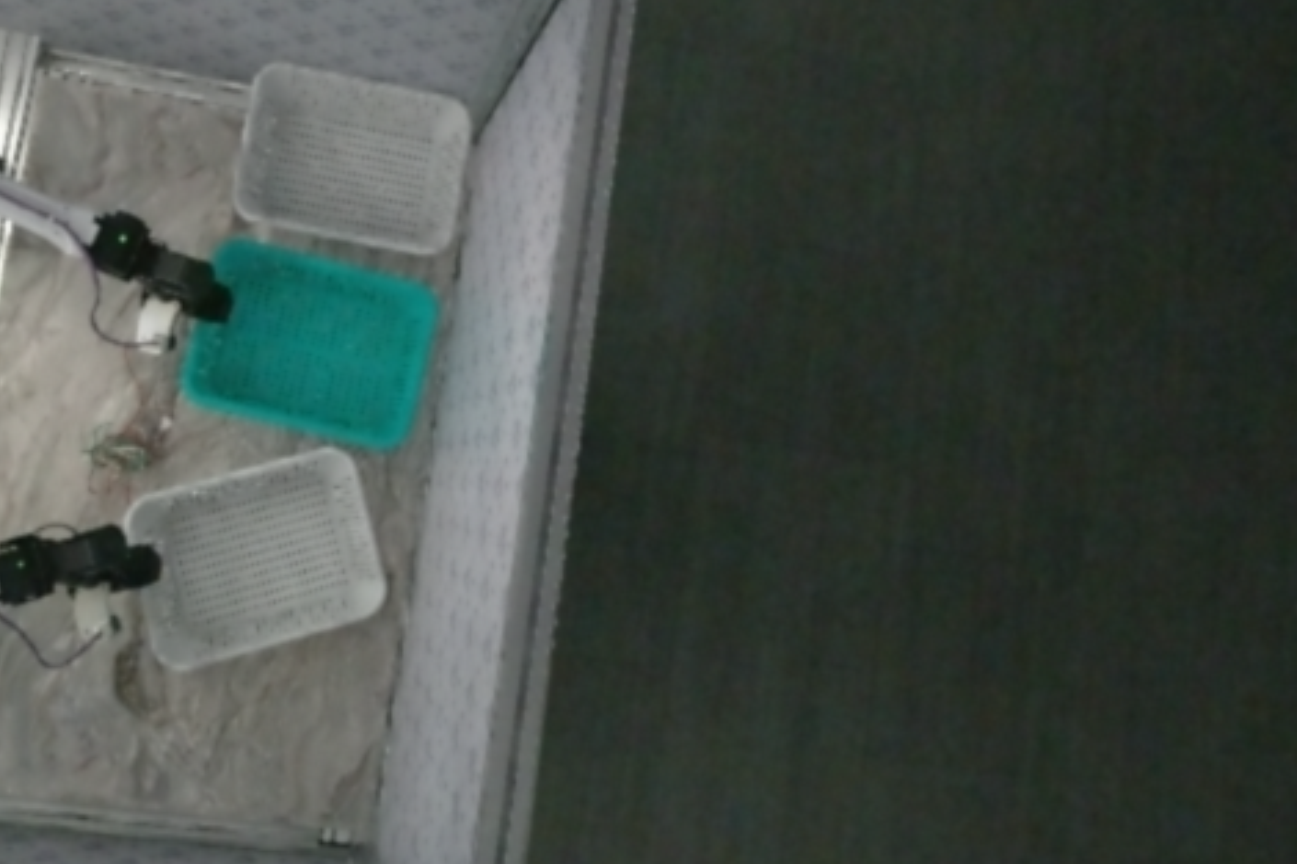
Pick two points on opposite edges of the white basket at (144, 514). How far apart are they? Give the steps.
True size: about 26.6 cm
Edges: (232, 472), (278, 645)
Size in the image = sqrt((278 - 232)^2 + (645 - 472)^2) = 179 px
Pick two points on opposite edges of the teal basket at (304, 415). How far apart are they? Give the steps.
True size: about 26.3 cm
Edges: (289, 427), (331, 262)
Size in the image = sqrt((331 - 289)^2 + (427 - 262)^2) = 170 px
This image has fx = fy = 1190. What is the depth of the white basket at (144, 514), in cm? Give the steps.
Depth = focal length * true size / size in the image = 1190 * 26.6 / 179 = 176.8 cm
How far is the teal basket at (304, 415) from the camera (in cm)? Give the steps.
Depth = focal length * true size / size in the image = 1190 * 26.3 / 170 = 184.1 cm
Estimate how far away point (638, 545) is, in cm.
278.9
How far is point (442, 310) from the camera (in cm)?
198.3
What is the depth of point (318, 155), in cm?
197.8
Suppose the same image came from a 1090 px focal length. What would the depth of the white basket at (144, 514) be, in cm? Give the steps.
Depth = focal length * true size / size in the image = 1090 * 26.6 / 179 = 162.0 cm
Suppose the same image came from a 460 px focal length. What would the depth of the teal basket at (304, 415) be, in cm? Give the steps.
Depth = focal length * true size / size in the image = 460 * 26.3 / 170 = 71.2 cm
